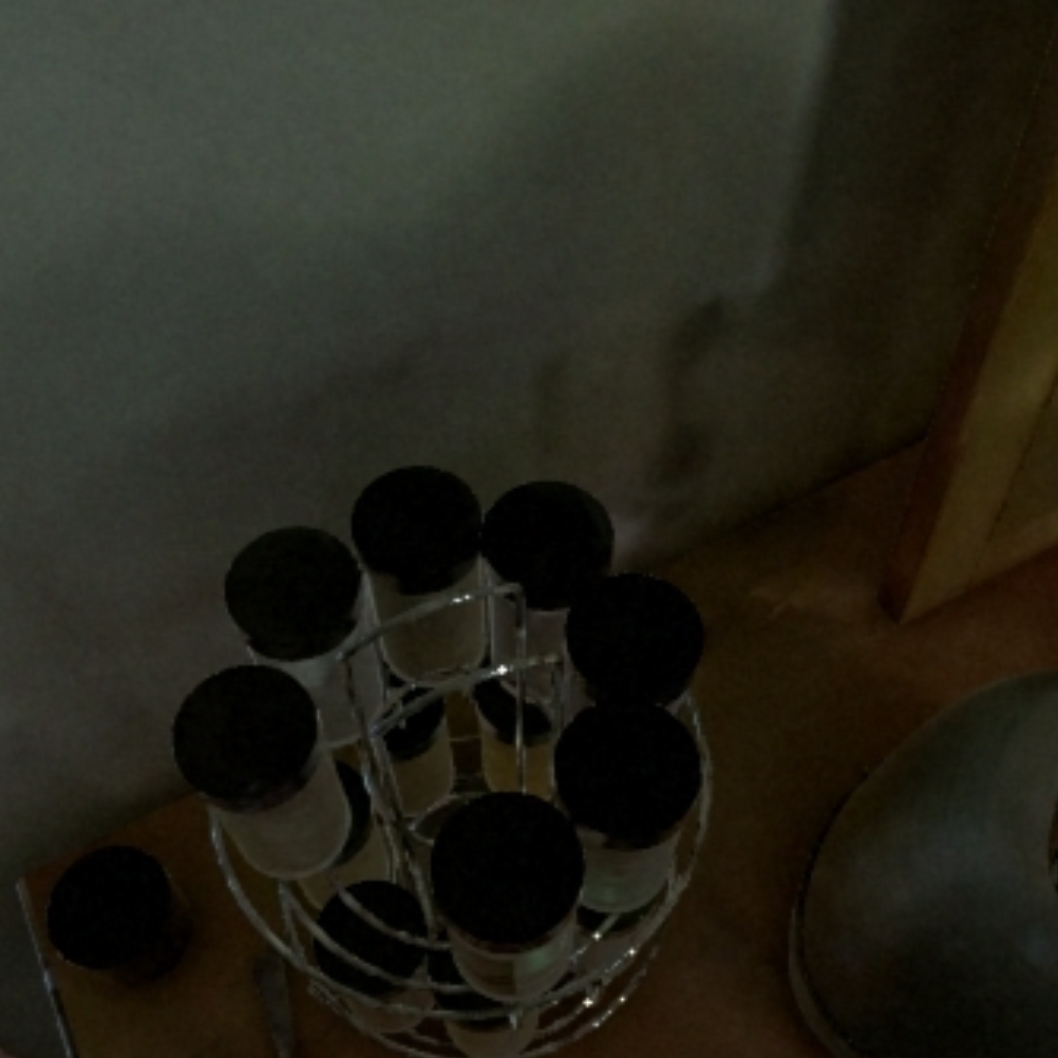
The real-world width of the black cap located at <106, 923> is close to 3 inches.
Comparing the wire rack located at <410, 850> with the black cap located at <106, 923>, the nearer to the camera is the wire rack.
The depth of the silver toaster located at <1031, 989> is 15 inches.
